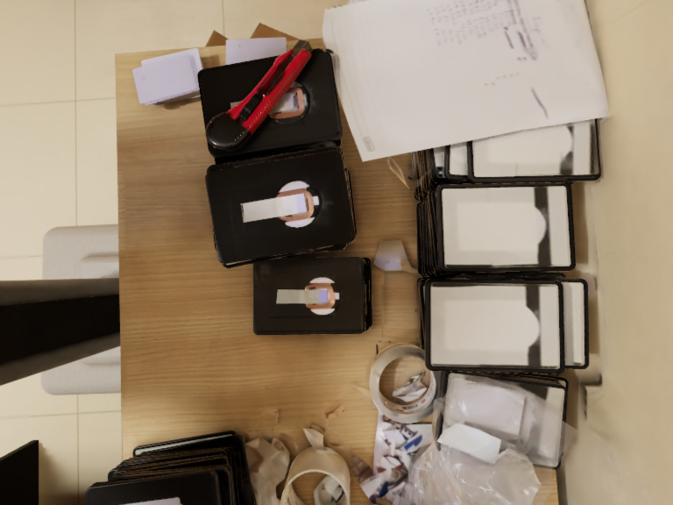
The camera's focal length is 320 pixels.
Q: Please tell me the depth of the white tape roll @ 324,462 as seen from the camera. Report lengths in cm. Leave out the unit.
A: 42.2
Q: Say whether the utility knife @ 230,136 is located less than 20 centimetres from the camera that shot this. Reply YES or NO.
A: NO.
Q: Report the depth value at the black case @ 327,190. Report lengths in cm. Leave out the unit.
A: 34.9
